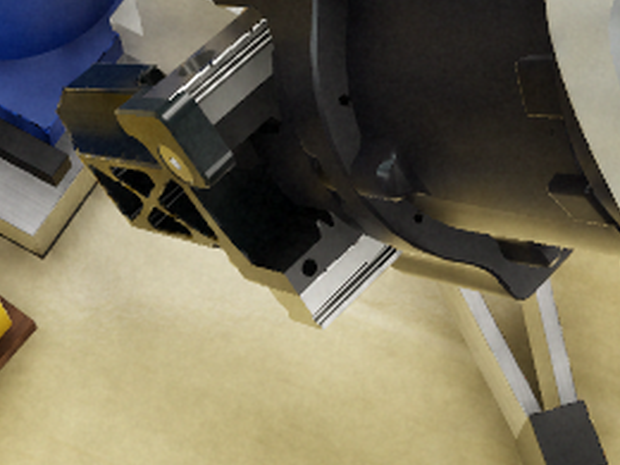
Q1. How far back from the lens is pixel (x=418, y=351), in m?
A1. 0.265

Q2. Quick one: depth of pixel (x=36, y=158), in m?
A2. 0.263

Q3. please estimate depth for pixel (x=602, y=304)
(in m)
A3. 0.270

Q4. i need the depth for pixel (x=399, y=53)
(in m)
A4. 0.152

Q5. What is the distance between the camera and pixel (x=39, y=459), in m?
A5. 0.256

